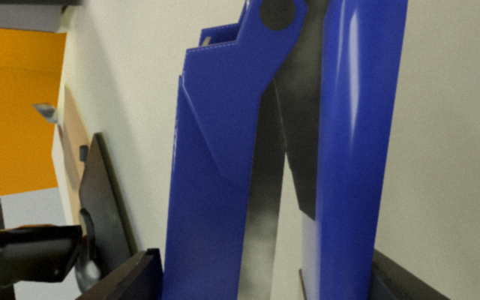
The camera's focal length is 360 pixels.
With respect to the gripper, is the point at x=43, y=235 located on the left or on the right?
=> left
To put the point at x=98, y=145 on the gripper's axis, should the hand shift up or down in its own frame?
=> down
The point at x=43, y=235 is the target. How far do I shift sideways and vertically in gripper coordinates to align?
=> left by 20.5 centimetres, down by 16.5 centimetres
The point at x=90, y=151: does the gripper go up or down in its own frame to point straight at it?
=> down
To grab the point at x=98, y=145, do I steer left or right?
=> left
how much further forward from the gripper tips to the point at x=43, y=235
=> 20.4 centimetres
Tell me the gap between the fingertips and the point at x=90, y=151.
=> 42.3 centimetres
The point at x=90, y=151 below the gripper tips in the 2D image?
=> no
